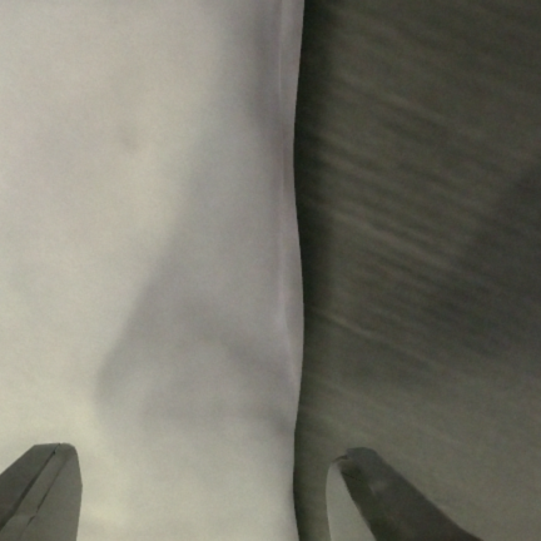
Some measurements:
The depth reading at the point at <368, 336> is 6.3 inches.
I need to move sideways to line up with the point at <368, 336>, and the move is 1.0 inches to the right.
